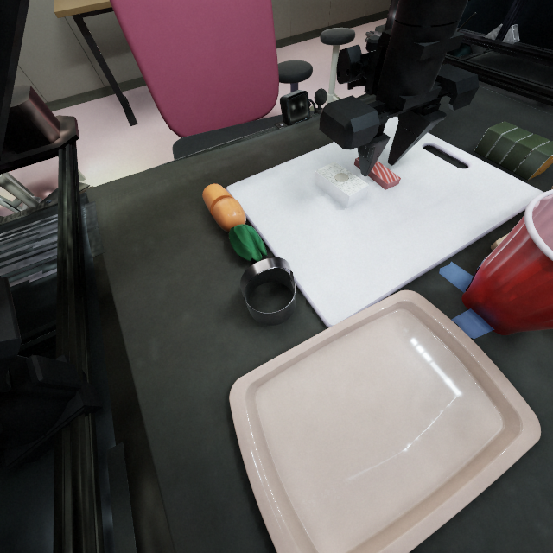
Prompt: Which has the larger distance to the camera, the point at (231, 330) or the red striped block @ (382, 175)?
a) the red striped block @ (382, 175) b) the point at (231, 330)
Response: a) the red striped block @ (382, 175)

Prompt: For this image, determine the depth of the point at (484, 340).
a) 226 mm b) 991 mm c) 474 mm d) 108 mm
Response: a) 226 mm

Prompt: Looking at this photo, what's the depth of the orange carrot @ (236, 224)?
a) 821 mm b) 301 mm c) 1356 mm d) 497 mm
Response: b) 301 mm

Prompt: depth of the white speckled block @ (342, 180)
a) 84 mm b) 322 mm c) 164 mm d) 630 mm
Response: b) 322 mm

Prompt: Which is nearest the camera out of the point at (390, 409) and the steel biscuit cutter @ (257, 278)?
a) the point at (390, 409) b) the steel biscuit cutter @ (257, 278)
Response: a) the point at (390, 409)

Prompt: is the tray @ (319, 454) closer than 130 mm to the camera
a) Yes b) No
Response: b) No

Prompt: I'm wondering how far the red striped block @ (382, 175) is from the white speckled block @ (342, 180).
a) 68 mm b) 35 mm
Response: a) 68 mm

